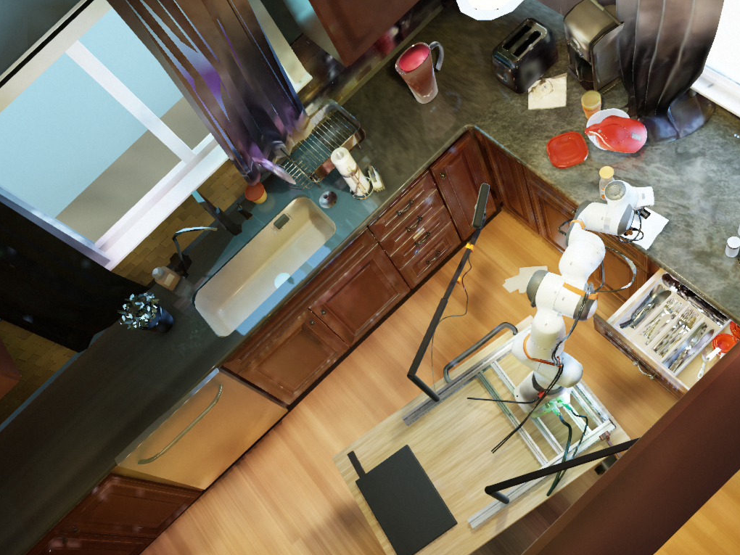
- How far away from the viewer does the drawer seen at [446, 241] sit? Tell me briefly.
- Looks like 3.74 m.
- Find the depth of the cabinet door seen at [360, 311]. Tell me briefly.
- Somewhere near 3.61 m.
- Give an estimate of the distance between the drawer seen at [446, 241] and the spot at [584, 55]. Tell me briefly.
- Looks like 1.24 m.
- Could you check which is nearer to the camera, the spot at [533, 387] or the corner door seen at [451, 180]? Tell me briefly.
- the spot at [533, 387]
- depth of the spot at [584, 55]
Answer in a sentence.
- I'd estimate 2.81 m.
